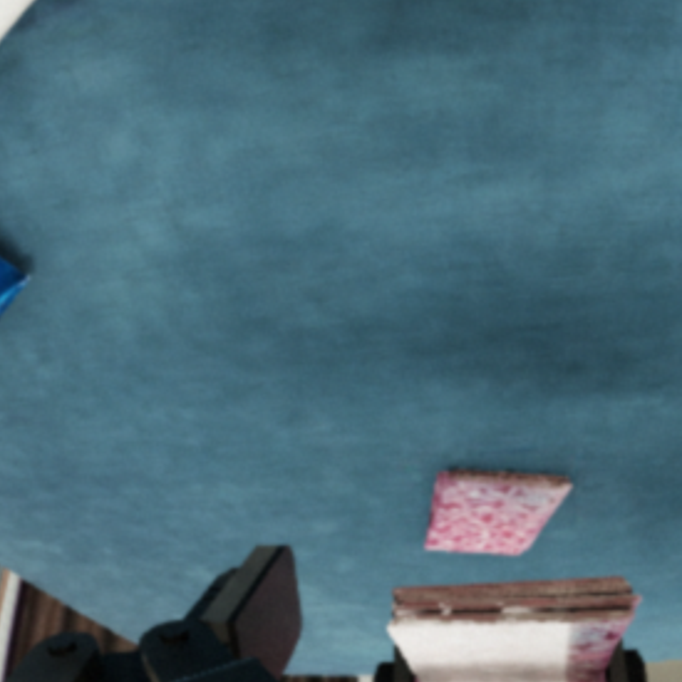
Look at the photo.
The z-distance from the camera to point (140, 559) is 455 millimeters.
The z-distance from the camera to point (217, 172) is 196 millimeters.
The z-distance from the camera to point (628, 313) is 222 millimeters.
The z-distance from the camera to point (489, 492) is 316 millimeters.
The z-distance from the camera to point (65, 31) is 162 millimeters.
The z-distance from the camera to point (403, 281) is 224 millimeters.
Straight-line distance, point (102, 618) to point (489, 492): 456 millimeters.
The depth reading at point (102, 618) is 602 millimeters.
